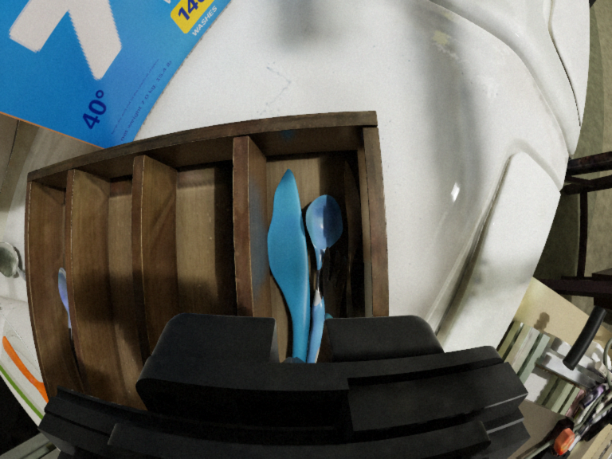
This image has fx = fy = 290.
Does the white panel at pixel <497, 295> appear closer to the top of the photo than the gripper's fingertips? Yes.
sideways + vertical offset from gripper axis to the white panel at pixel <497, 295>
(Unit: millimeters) 179 millimetres to the right / 13 millimetres down.
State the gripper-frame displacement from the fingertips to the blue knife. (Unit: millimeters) 5 millimetres to the left / 40 millimetres up / 58 millimetres forward.
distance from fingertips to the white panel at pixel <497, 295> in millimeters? 189 millimetres.
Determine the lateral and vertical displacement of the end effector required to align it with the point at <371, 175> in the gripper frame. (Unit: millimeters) 42 millimetres to the right / 94 millimetres up.
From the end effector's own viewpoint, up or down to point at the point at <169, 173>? Up.
